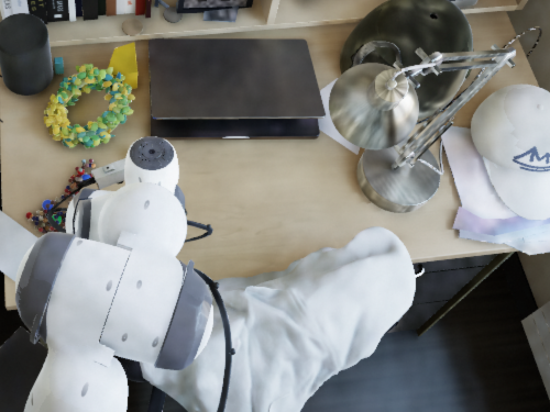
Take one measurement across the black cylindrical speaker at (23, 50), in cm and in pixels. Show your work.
Physical span ≈ 18.0 cm
Opposite edges: (18, 13), (29, 95)
Span in pixels = √((29 - 18)² + (95 - 13)²) = 83 px
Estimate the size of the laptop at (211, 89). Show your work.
Physical span ≈ 35.3 cm
Opposite edges: (149, 89), (318, 89)
Span in pixels = 318 - 149 = 169 px
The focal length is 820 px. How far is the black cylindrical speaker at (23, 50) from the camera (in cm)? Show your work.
Distance from the camera = focal length · physical span / span in pixels = 820 · 18.0 / 83 = 177.8 cm
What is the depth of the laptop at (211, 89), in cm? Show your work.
Distance from the camera = focal length · physical span / span in pixels = 820 · 35.3 / 169 = 171.3 cm
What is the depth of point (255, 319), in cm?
131.2
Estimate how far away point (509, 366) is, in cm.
225.2
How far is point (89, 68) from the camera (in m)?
1.71
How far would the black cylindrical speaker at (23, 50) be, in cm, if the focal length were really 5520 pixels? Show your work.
Distance from the camera = focal length · physical span / span in pixels = 5520 · 18.0 / 83 = 1197.1 cm
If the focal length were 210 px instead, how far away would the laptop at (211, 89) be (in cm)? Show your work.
Distance from the camera = focal length · physical span / span in pixels = 210 · 35.3 / 169 = 43.9 cm
